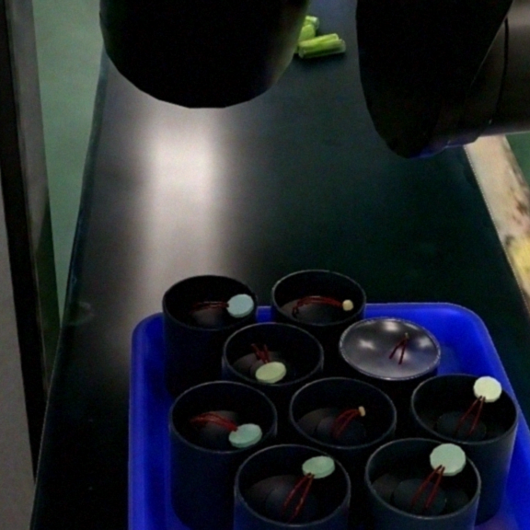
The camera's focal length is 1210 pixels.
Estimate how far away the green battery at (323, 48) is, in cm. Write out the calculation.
Actual size ≈ 5.2 cm
Endpoints: (299, 53), (345, 45)
Size in pixels = sqrt((345 - 299)^2 + (53 - 45)^2) = 47 px
Depth = focal length * actual size / size in pixels = 1210 * 5.2 / 47 = 133.9 cm
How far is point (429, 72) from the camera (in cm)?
39.7
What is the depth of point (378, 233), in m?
0.994
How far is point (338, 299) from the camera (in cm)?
82.7
